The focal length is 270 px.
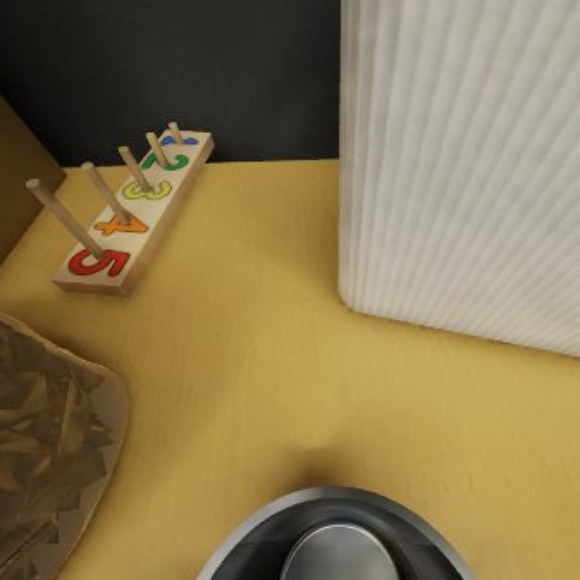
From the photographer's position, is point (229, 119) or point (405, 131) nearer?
point (405, 131)

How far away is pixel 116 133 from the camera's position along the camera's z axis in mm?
364

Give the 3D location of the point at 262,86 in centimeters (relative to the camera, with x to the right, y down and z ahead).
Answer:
(-1.8, -19.4, 33.9)

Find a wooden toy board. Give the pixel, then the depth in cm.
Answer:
(105, 255), 22.7 cm

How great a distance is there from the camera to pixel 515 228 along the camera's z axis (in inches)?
4.05

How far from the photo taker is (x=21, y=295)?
0.754 ft

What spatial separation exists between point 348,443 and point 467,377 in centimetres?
8.6

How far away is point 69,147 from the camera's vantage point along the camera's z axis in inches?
14.83

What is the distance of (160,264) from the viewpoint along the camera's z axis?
0.781ft

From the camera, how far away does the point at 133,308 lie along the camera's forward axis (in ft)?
0.691

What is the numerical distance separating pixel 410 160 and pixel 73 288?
23.1 cm

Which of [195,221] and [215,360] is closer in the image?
[215,360]

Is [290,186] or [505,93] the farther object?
[290,186]

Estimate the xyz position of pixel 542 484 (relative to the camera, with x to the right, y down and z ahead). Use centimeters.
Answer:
(13.3, 10.2, 10.3)

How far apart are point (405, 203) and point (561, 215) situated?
0.185 ft

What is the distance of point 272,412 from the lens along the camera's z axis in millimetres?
148

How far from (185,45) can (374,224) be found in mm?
290

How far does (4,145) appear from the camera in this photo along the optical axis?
0.911 feet
